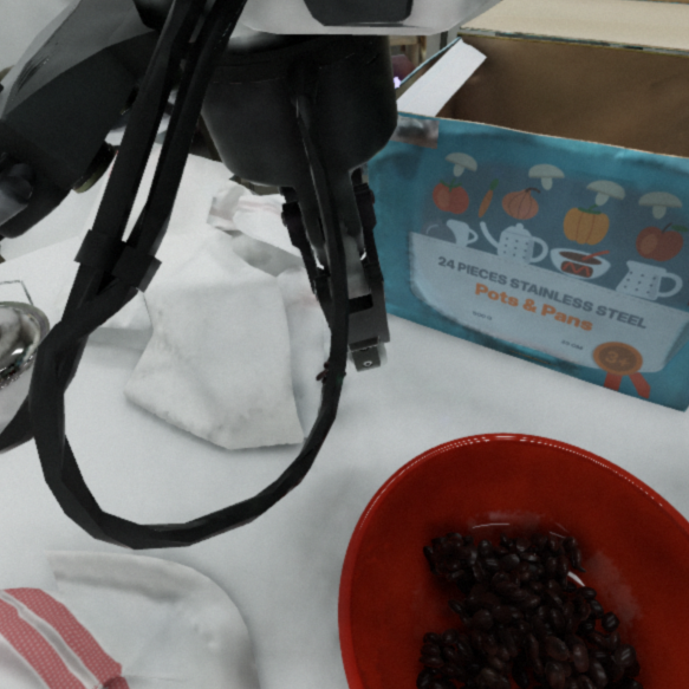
**Can you measure the spot at (x=418, y=540) to the spot at (x=389, y=401)? (in cm) Round it. Don't use digits.**
eleven centimetres

**Compute the depth of the spot at (x=147, y=362) in camera coordinates. (in cm) Round it. Don't use digits.**
thirty-six centimetres

**whether the spot at (x=59, y=416) is farther from the viewer than the spot at (x=418, y=540)
Yes or no?**
no

